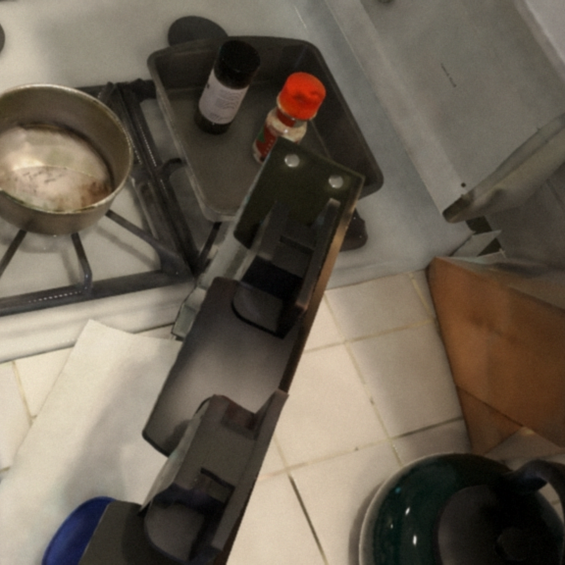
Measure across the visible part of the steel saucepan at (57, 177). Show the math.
Physical size: about 16.1 cm
Edge pixels: (46, 83), (64, 235)
Size in pixels = sqrt((64 - 46)^2 + (235 - 83)^2) = 153 px
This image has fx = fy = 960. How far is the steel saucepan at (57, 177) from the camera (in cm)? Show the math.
Depth = focal length * physical size / size in pixels = 960 * 16.1 / 153 = 101.0 cm
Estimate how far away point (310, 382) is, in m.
0.97
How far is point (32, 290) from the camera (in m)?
0.98
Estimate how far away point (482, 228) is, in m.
1.16
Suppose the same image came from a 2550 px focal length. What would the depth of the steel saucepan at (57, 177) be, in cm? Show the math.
Depth = focal length * physical size / size in pixels = 2550 * 16.1 / 153 = 268.3 cm
